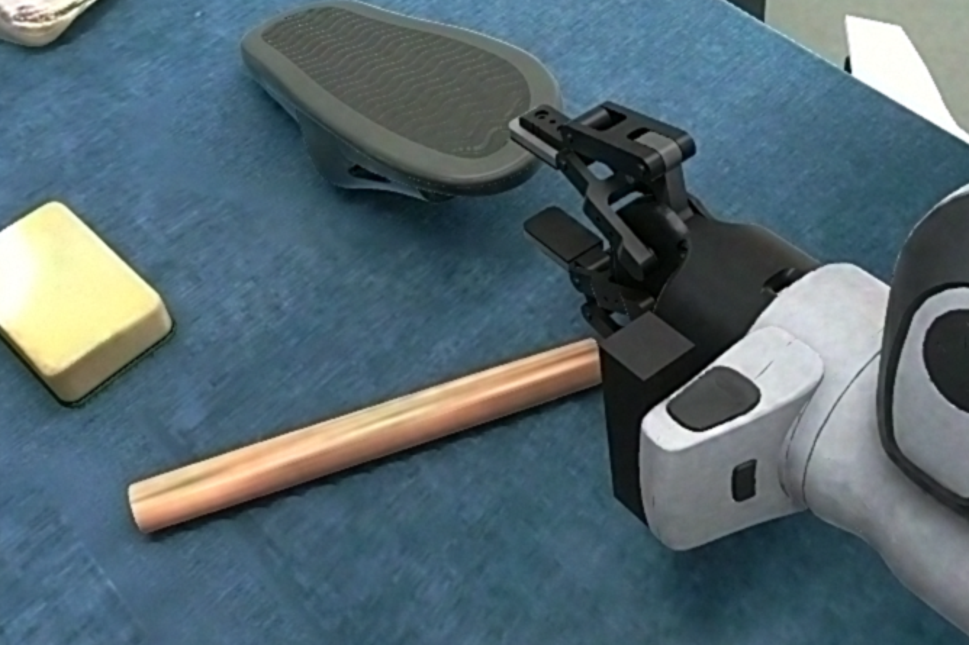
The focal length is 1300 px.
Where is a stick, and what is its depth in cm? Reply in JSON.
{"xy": [302, 445], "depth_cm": 62.7}
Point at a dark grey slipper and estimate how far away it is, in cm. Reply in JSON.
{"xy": [462, 109], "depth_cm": 66.4}
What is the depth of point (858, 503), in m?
0.459
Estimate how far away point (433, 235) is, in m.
0.736
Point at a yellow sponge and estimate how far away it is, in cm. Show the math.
Location: (83, 329)
Edges: (9, 349), (114, 253)
Apparent size = sqrt((114 - 9)^2 + (349 - 253)^2) = 142 px
Real size ≈ 7.3 cm
Depth = focal length * real size / apparent size = 1300 * 7.3 / 142 = 66.8 cm
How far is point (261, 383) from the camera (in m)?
0.681
